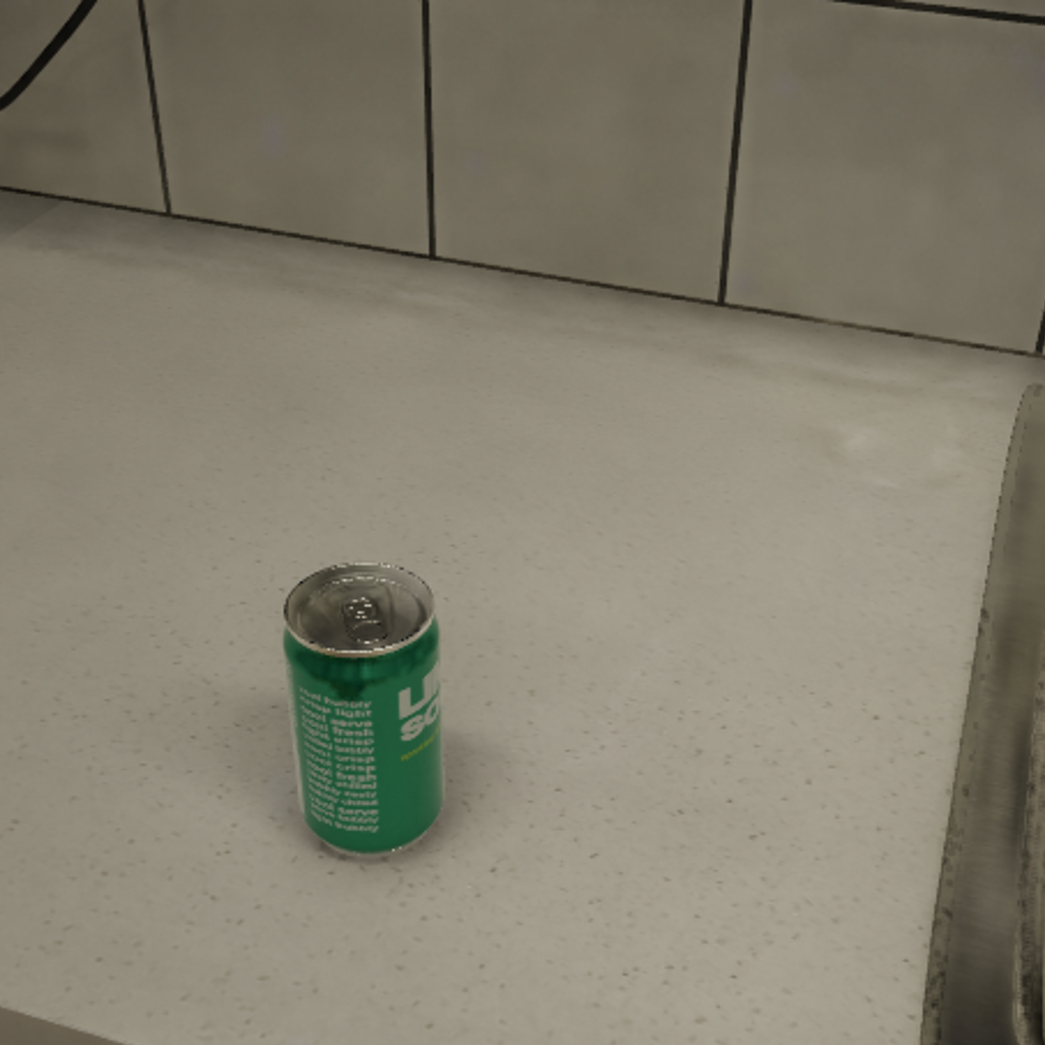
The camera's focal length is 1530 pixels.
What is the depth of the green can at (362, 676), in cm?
58.4
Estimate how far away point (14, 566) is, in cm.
74.6
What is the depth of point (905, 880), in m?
0.595
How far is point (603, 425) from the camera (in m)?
0.871
